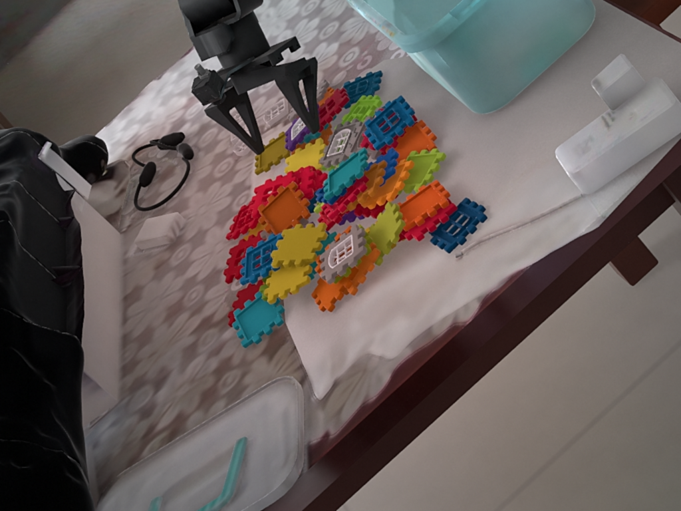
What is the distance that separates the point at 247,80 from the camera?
6.188 ft

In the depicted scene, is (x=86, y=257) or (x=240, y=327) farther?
(x=86, y=257)

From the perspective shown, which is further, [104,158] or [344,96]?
[104,158]

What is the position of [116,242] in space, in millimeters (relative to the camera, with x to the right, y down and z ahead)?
(-269, -16, 2123)

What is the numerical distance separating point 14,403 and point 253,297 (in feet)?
0.870

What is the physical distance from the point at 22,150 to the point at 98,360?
0.999 ft

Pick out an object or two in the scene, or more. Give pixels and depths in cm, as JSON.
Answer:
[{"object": "teal waffle block", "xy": [345, 179], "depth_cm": 177.3}, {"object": "grey waffle block", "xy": [348, 128], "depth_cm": 190.0}, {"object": "yellow waffle block", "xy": [295, 248], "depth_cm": 176.0}, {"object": "white charger plug", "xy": [161, 225], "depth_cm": 205.5}, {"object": "white power strip", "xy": [617, 146], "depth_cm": 152.6}, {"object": "white window insert", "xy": [268, 113], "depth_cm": 209.7}]

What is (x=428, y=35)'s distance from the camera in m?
1.685

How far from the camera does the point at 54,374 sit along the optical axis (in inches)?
69.43

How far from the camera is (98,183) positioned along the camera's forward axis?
219.9 cm

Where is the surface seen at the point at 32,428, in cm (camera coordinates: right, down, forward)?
(-29.9, 16.8, 171.1)

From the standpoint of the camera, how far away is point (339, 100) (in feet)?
6.389

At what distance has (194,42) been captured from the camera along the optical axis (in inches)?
74.76

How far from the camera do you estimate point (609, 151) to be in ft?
5.015

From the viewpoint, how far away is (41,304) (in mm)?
1835

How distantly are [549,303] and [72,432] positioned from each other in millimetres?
493

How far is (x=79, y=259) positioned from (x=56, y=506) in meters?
0.340
